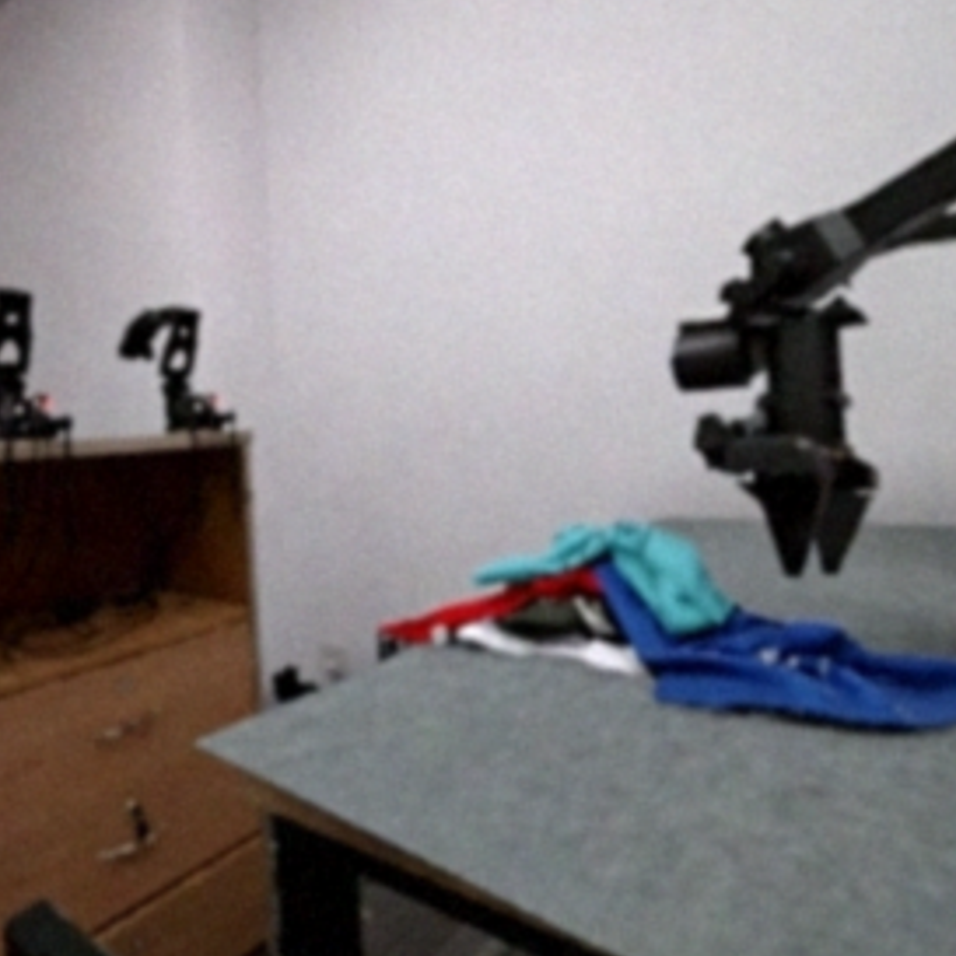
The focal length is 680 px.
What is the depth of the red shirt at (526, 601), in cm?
69.7
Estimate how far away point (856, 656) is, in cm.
51.9
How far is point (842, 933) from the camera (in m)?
0.287
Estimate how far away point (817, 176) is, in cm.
128.2
